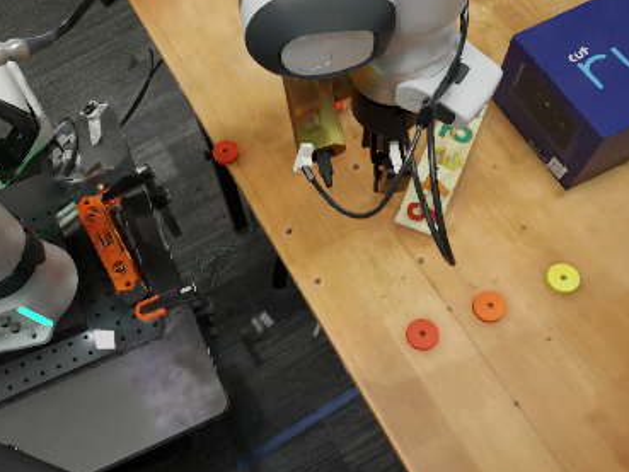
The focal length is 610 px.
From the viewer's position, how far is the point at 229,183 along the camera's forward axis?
1.502 meters

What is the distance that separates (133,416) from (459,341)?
1.496 feet

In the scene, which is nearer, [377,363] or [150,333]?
[377,363]

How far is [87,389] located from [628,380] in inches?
27.26

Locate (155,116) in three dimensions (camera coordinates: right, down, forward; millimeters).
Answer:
(-521, -391, 1951)

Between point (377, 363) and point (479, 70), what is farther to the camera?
point (377, 363)

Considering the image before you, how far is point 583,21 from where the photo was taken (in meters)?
0.781

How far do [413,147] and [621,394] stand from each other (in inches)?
17.26

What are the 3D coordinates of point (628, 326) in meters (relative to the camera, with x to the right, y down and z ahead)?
(0.355, 0.104, 0.747)

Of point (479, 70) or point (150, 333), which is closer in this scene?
point (479, 70)

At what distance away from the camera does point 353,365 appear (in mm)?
732

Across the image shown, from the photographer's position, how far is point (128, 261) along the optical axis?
2.876ft

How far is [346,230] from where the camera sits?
807 mm

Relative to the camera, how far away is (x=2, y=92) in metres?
0.867

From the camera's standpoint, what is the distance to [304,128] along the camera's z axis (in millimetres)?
558

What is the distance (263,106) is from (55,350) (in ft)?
1.549

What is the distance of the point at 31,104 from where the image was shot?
2.995ft
